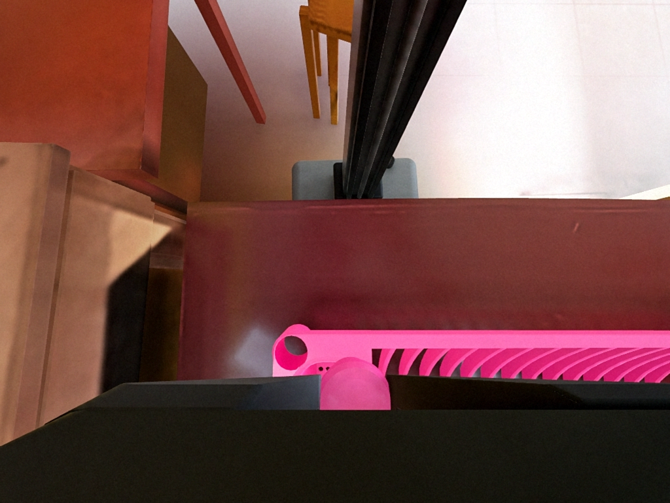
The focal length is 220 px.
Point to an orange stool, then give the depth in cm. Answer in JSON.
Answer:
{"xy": [332, 21], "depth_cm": 60.0}

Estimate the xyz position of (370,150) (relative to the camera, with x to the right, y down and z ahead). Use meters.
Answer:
(0.071, -0.205, 0.453)

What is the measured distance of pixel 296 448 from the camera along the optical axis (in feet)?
0.057

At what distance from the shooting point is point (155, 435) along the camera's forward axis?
1.8 centimetres

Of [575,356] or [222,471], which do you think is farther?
[575,356]

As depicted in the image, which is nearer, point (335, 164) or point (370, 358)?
point (370, 358)

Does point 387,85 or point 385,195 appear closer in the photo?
point 387,85

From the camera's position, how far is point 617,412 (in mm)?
20

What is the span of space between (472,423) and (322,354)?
0.504ft

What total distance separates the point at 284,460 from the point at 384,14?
31.3 cm

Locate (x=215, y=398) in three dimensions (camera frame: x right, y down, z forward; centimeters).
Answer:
(-1.2, 1.5, 2.3)

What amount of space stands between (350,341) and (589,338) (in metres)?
0.173

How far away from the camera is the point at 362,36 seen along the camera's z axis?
24.6cm

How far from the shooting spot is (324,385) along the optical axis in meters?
0.085

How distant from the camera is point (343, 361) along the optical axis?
0.090 m

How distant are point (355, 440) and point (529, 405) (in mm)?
24

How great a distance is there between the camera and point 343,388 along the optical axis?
8.3 cm

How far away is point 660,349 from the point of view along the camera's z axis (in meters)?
0.166
